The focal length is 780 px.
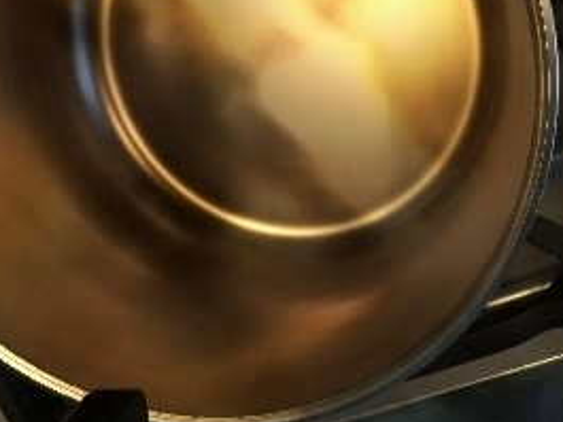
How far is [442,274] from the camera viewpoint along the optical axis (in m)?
0.21

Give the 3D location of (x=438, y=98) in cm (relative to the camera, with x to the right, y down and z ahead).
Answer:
(5.4, -3.9, 26.1)

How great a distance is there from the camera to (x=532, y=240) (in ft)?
0.89

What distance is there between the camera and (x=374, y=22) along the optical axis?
26.0 centimetres

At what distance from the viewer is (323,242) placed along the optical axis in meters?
0.29

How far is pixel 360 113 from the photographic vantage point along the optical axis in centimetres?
27.1

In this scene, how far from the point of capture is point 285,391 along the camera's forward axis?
0.21 meters

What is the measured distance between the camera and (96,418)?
95 mm

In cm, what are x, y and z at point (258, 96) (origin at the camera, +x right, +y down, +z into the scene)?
(-0.7, -4.0, 28.0)

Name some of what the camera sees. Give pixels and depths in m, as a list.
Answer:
- stainless steel pot (139, 128): 0.296 m

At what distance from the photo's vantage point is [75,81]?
0.29 meters
